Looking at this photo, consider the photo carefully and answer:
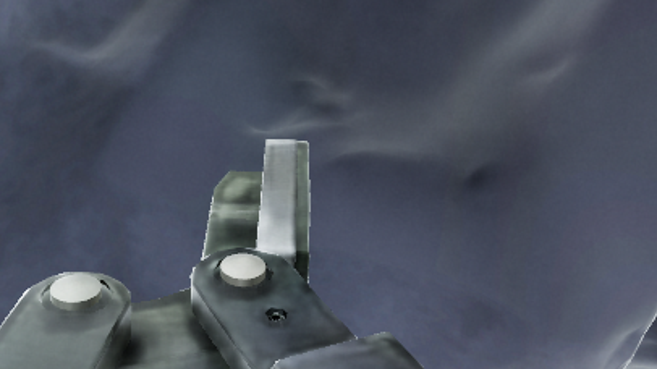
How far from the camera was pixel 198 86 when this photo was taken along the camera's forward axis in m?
0.223

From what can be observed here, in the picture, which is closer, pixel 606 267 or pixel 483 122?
pixel 483 122

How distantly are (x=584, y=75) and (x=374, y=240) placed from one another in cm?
6.5

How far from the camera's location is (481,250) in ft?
0.877

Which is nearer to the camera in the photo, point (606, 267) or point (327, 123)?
point (327, 123)

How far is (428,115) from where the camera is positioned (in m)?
0.228

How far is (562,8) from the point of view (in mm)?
210

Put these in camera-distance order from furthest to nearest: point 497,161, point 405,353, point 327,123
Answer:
point 497,161
point 327,123
point 405,353

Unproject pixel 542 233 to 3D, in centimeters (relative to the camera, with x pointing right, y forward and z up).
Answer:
(5.4, 26.8, -1.2)

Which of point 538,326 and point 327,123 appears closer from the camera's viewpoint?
point 327,123

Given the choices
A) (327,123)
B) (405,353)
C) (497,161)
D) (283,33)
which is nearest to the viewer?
(405,353)

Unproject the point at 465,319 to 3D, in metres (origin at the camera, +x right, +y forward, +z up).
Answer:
(0.035, 0.273, -0.035)

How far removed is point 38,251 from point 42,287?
135mm

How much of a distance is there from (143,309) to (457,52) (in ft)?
0.346

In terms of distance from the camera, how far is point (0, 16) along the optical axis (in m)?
0.204

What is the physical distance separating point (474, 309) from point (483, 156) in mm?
43

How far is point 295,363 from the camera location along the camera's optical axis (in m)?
0.098

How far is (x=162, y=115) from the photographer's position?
230 mm

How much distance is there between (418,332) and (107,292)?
16.8 cm

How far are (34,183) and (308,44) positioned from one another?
7.2cm

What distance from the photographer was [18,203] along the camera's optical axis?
0.234m

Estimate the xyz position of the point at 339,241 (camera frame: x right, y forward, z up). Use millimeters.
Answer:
(3, 259, -14)

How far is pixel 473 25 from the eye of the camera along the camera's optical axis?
0.201 metres
